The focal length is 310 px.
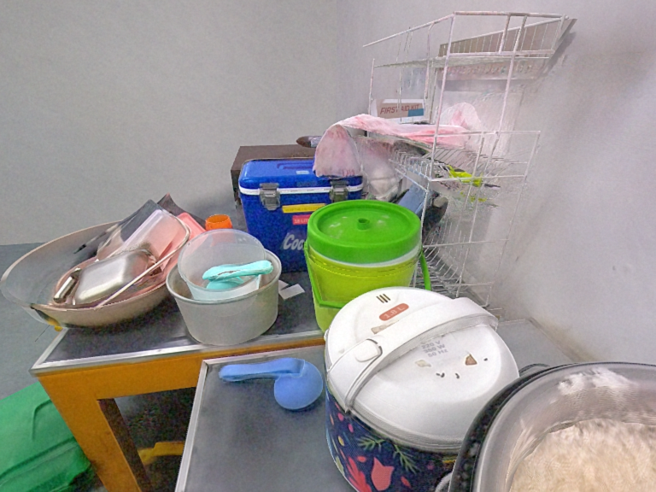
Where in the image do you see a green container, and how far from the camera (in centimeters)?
(367, 235), 57.9 centimeters

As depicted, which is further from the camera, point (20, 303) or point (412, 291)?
point (20, 303)

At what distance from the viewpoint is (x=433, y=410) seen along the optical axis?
338mm

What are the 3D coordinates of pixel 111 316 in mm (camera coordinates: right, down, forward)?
(-468, 152, 675)

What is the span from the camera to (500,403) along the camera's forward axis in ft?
0.823

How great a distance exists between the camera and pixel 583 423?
0.271 meters

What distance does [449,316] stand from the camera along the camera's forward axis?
0.427 m

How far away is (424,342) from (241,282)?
39.1 centimetres

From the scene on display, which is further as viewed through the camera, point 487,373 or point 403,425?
point 487,373

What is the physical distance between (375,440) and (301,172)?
658 millimetres

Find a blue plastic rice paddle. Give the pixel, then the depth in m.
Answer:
[307,389], 0.563 m

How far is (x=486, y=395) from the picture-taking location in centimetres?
35.6

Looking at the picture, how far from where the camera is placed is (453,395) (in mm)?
350

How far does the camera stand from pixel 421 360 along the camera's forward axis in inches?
15.11

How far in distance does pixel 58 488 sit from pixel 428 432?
34.77 inches

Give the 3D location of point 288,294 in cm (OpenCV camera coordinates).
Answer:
(-10.4, 12.6, 81.7)

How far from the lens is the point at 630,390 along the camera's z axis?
0.267 m

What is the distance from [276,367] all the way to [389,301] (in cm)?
25.4

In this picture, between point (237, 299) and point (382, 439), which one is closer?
point (382, 439)

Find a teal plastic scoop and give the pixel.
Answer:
(247, 271)
